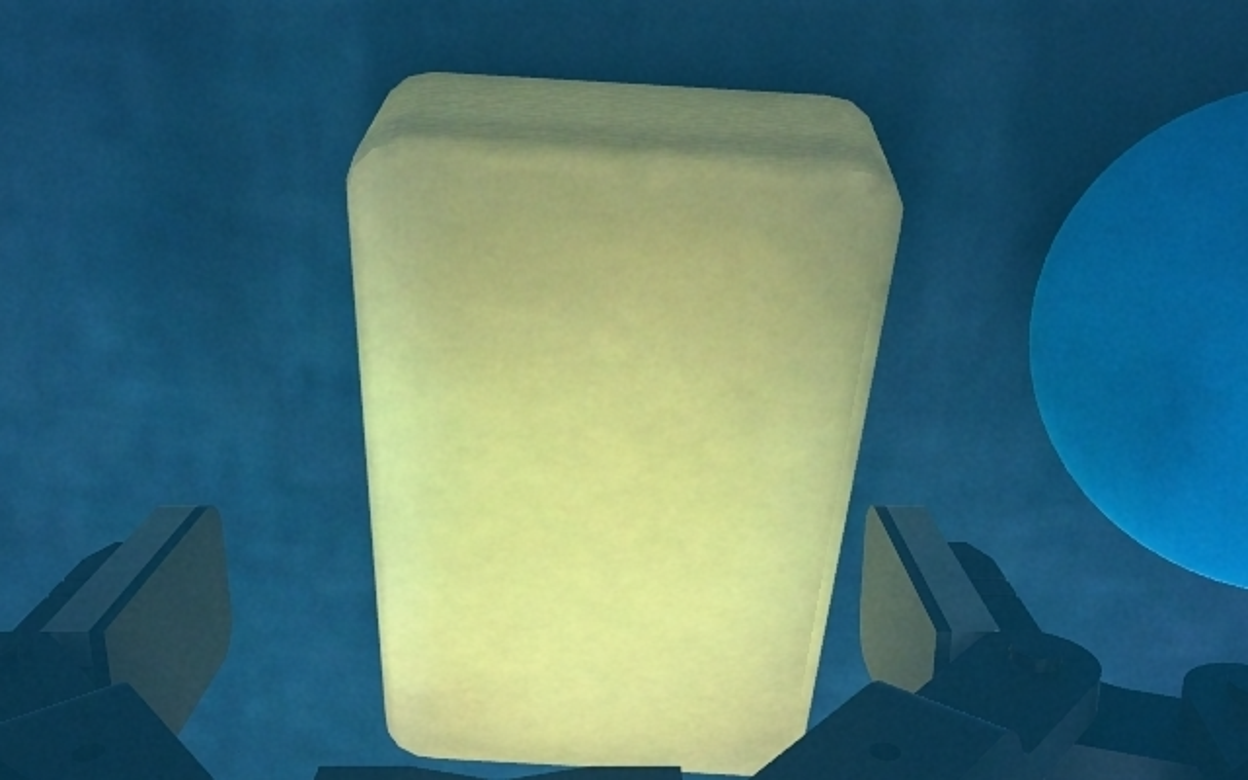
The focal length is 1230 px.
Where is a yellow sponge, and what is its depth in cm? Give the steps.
Pixel: (531, 453)
Endpoints: (362, 410), (859, 440)
Apparent span = √((859 − 362)² + (440 − 410)²) = 498 px
Real span ≈ 6.9 cm
Depth = focal length × real span / apparent span = 1230 × 6.9 / 498 = 17.0 cm
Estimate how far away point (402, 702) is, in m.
0.200
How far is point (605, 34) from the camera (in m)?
0.170
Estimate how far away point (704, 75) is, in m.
0.172
